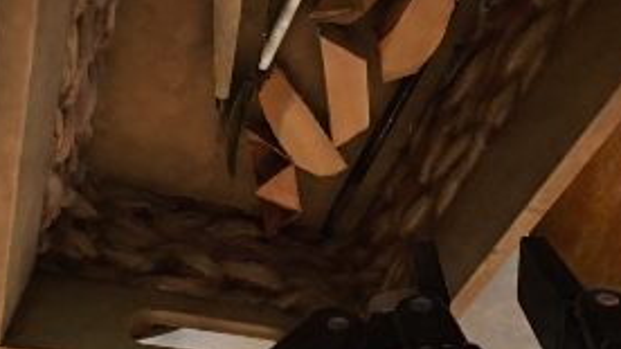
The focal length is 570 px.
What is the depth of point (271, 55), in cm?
27.6
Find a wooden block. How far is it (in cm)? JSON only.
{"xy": [349, 118], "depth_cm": 29.0}
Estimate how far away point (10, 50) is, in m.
0.16
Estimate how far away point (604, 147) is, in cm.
36.0
